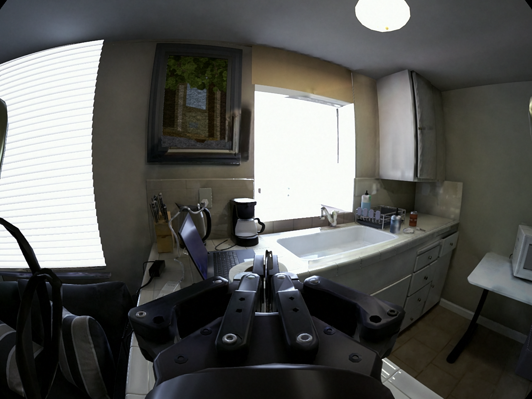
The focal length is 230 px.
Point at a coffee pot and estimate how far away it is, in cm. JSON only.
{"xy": [246, 228], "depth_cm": 119.1}
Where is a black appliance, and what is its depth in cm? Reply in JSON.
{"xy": [245, 213], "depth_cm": 119.3}
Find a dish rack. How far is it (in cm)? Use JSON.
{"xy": [374, 222], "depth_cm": 165.3}
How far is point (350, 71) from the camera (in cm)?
157.3
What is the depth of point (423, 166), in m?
1.49
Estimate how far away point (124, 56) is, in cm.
98.6
